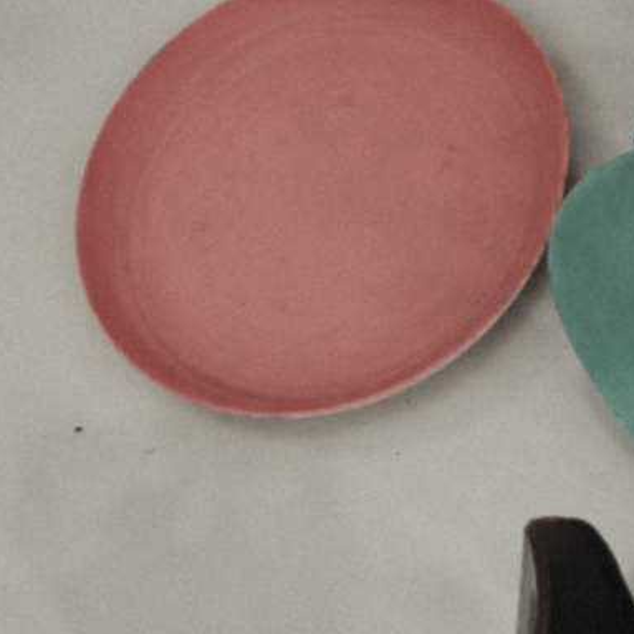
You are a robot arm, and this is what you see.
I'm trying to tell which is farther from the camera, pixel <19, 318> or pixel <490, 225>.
Pixel <19, 318>.
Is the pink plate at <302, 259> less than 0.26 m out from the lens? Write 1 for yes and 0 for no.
0
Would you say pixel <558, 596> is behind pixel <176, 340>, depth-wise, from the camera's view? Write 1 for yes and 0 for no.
0
